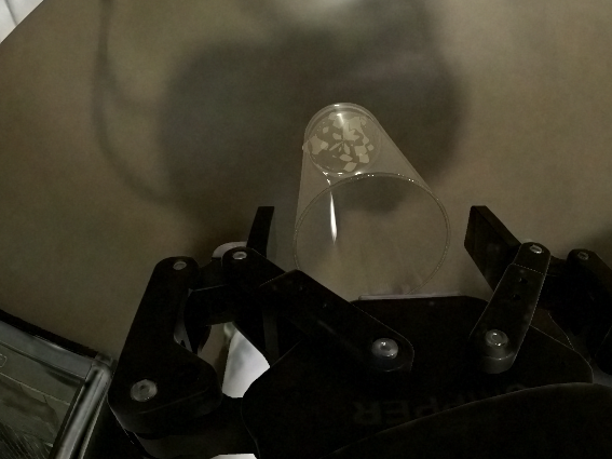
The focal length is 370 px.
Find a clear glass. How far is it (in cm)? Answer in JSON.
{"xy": [378, 251], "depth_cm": 22.0}
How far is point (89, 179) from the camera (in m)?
0.315
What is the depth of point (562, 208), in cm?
34.1
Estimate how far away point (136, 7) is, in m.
0.242
